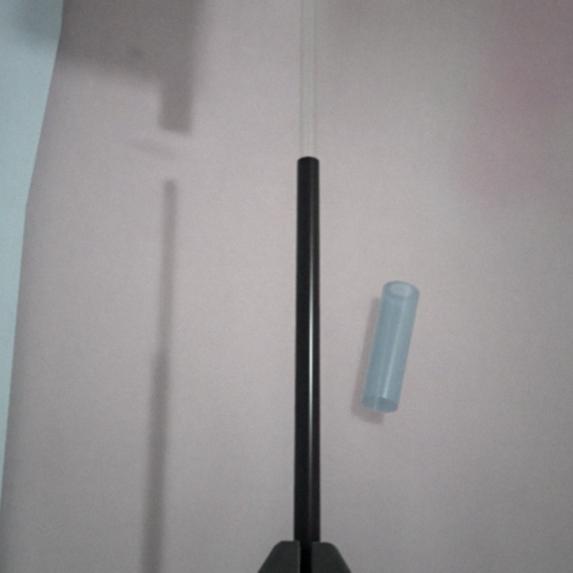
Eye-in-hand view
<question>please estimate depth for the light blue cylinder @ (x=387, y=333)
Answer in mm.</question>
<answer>Maybe 194 mm.</answer>
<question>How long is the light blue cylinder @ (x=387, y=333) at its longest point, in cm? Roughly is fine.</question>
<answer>About 3 cm.</answer>
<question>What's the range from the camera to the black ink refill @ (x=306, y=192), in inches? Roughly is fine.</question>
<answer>Roughly 5 in.</answer>
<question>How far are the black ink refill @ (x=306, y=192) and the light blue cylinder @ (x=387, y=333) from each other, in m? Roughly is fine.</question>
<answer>That's roughly 0.07 m.</answer>
